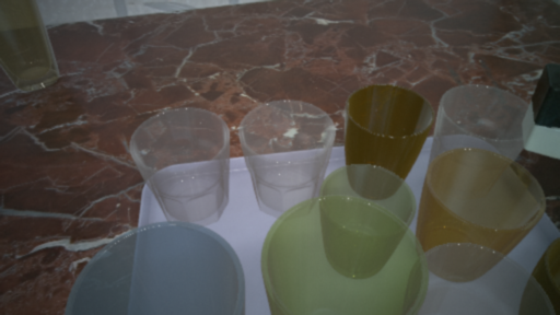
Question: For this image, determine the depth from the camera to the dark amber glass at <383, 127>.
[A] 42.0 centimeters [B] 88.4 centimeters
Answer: A

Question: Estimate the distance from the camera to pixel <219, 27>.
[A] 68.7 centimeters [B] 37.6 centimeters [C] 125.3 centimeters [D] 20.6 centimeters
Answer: A

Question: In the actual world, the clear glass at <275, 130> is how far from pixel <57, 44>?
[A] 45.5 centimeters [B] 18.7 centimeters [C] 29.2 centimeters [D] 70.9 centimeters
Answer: A

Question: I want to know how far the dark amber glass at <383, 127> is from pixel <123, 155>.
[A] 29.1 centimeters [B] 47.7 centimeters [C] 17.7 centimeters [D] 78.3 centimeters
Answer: A

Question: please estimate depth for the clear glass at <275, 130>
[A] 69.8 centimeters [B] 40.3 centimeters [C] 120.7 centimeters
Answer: B

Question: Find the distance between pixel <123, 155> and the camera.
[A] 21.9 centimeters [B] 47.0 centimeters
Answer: B

